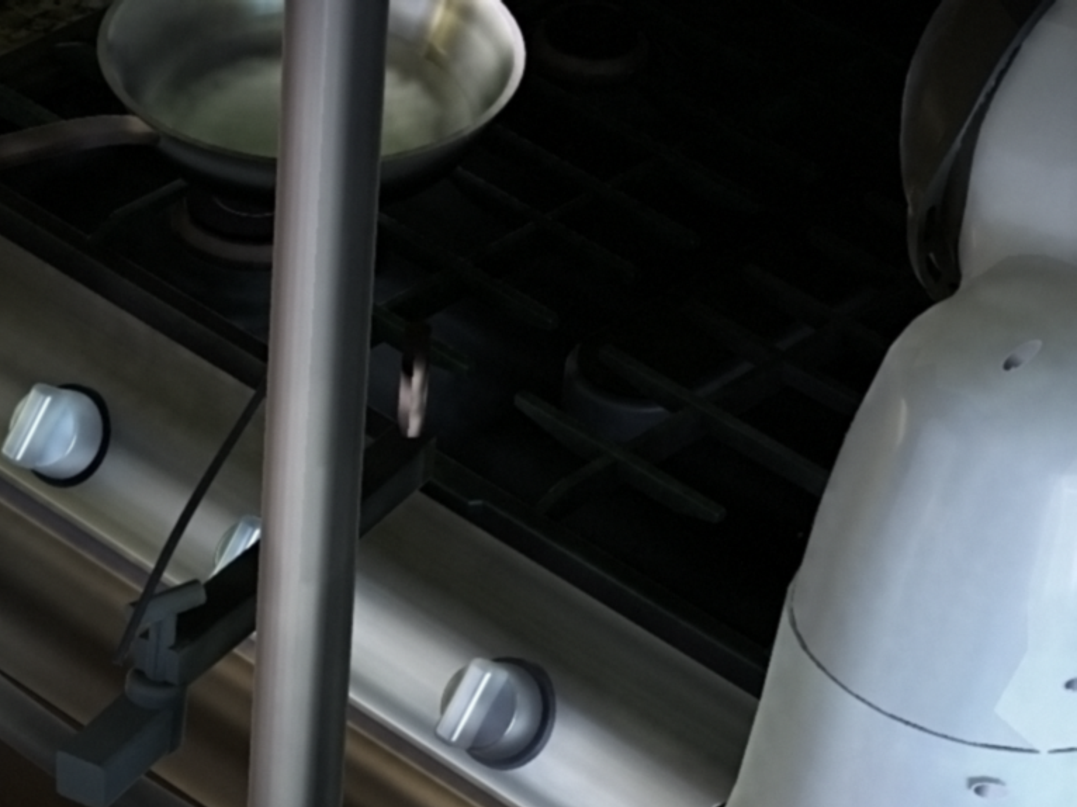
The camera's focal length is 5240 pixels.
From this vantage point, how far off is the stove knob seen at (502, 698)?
7.5 feet
